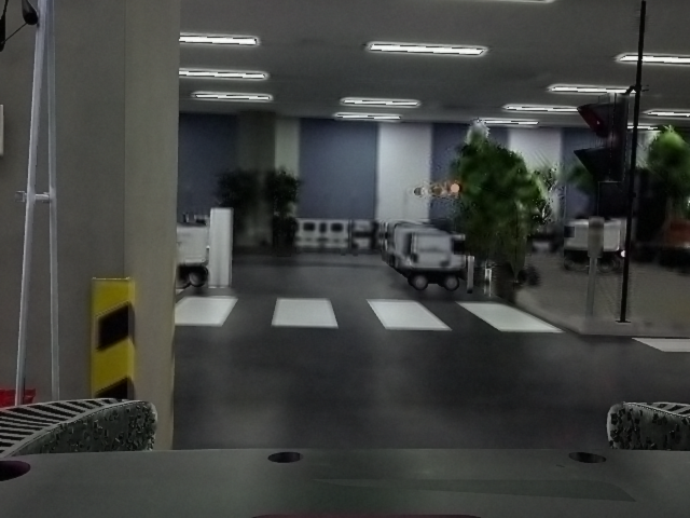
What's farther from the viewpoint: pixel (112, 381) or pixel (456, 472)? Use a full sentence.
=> Seen from the camera, of pixel (112, 381) and pixel (456, 472) the further one is pixel (112, 381).
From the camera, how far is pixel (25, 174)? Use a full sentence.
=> By my estimate, pixel (25, 174) is 6.6 feet from the camera.
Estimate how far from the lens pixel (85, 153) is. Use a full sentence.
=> Seen from the camera, pixel (85, 153) lies at a depth of 6.6 feet.
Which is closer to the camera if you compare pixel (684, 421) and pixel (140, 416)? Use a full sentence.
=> Of pixel (140, 416) and pixel (684, 421), the one nearer the lens is pixel (684, 421).
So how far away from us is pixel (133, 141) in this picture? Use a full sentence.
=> The camera's distance to pixel (133, 141) comes out to 6.8 feet.
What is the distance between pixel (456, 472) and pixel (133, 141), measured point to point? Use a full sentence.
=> The vector from pixel (456, 472) to pixel (133, 141) has a length of 7.0 feet.
